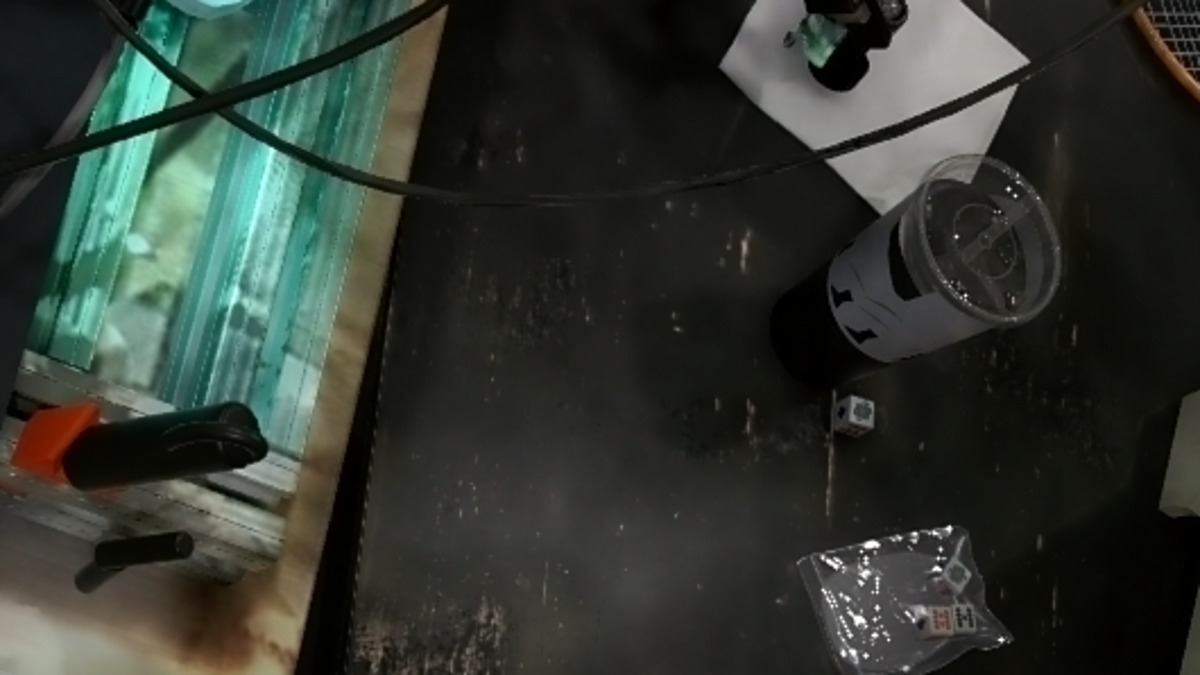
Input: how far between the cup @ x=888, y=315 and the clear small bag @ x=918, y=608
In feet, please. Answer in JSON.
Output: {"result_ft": 0.5}
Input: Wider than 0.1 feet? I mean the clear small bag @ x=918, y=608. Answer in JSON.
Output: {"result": true}
